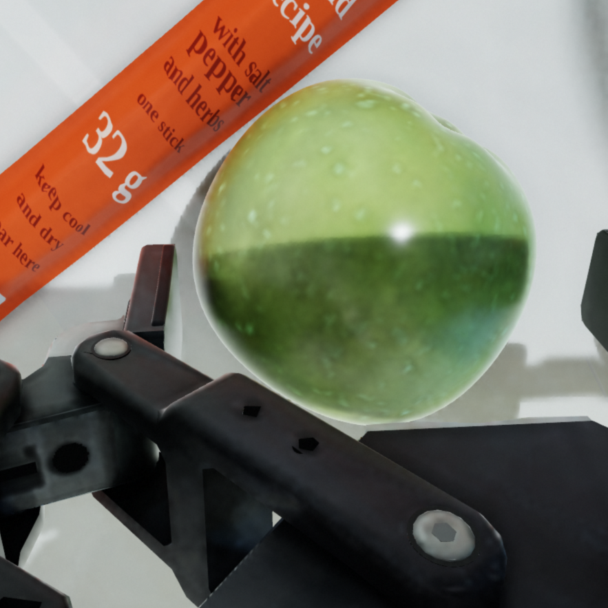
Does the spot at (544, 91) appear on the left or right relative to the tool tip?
right
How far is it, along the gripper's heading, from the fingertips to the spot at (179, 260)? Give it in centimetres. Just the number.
3.2
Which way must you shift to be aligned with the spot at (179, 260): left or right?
left
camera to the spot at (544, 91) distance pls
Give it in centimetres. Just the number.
19.4
